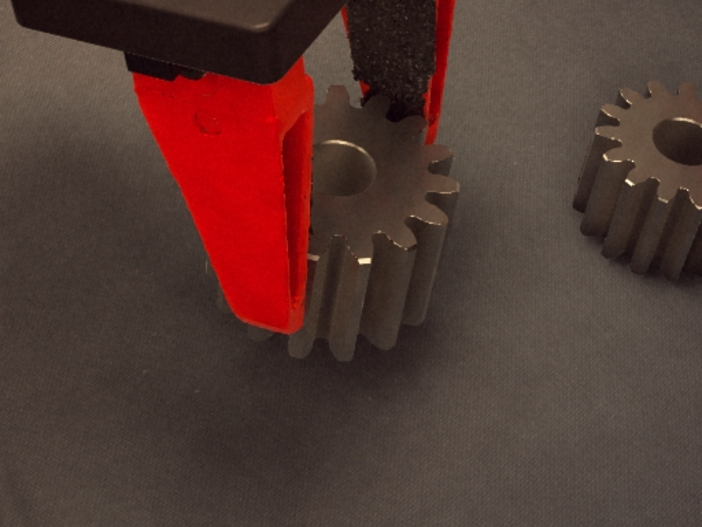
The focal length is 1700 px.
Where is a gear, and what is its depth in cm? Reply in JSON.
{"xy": [634, 170], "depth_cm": 38.5}
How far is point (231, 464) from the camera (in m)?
0.351
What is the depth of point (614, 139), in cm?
39.2
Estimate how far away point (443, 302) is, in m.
0.387
